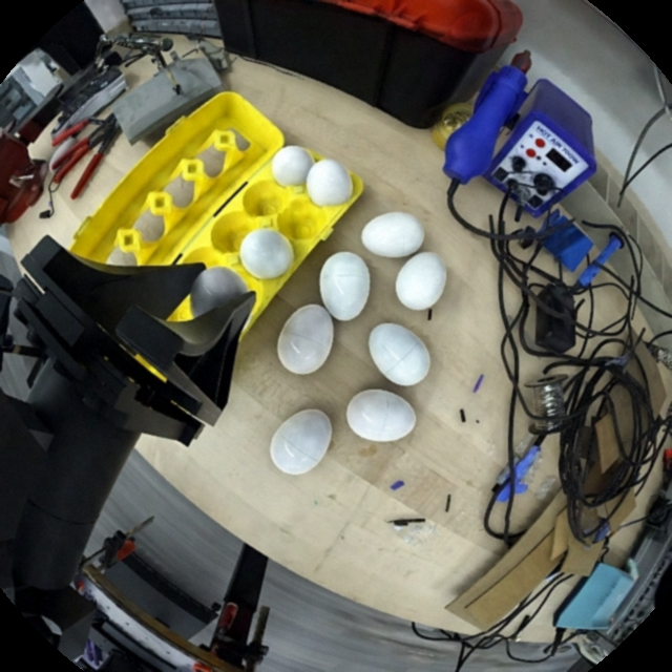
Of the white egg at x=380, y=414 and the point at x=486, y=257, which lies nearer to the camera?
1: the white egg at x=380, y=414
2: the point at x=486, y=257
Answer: 1
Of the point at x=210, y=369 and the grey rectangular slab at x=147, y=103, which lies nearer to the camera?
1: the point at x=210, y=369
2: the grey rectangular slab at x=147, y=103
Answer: 1
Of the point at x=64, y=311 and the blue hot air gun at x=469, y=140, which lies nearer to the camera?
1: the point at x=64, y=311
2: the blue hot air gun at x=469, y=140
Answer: 1
